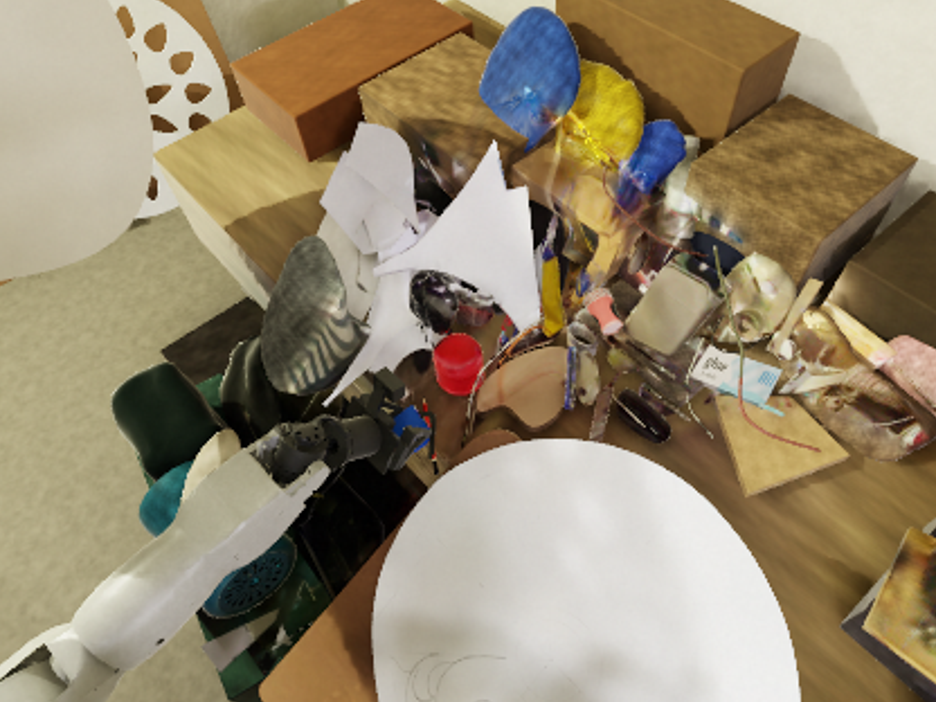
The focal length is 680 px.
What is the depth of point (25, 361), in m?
1.915
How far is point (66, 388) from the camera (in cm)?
185.7
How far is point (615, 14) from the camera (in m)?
1.274
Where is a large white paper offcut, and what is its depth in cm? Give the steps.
Position in the image: (471, 226)
Edges: (441, 215), (539, 309)
Apparent size = √((539 - 441)² + (309 - 215)²) = 136 px
Real size ≈ 25.0 cm
Depth = focal length × real size / apparent size = 680 × 25.0 / 136 = 125.0 cm
